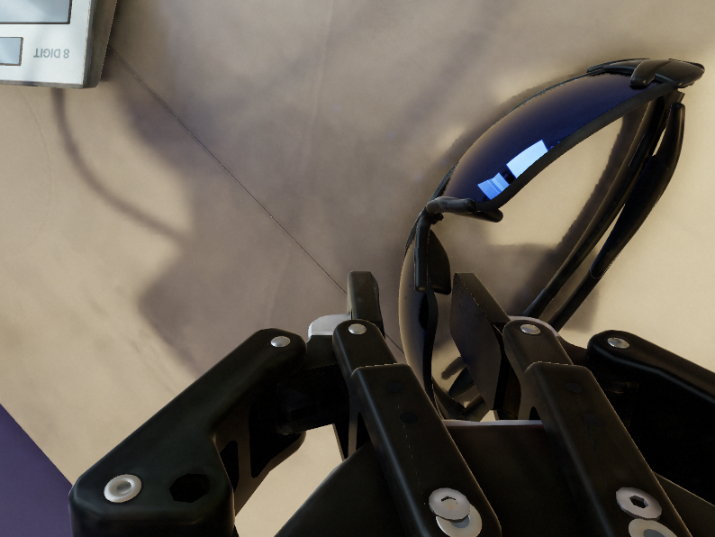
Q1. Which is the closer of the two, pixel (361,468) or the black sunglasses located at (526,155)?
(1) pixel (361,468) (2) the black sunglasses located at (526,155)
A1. (1) pixel (361,468)

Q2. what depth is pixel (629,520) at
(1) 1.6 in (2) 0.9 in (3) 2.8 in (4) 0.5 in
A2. (3) 2.8 in

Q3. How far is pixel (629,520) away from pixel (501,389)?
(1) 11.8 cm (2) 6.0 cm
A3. (2) 6.0 cm

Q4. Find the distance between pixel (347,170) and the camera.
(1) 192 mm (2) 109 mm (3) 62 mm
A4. (1) 192 mm

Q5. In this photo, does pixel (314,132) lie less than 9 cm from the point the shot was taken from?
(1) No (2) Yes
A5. (1) No

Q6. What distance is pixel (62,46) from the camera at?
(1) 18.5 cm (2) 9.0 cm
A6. (1) 18.5 cm

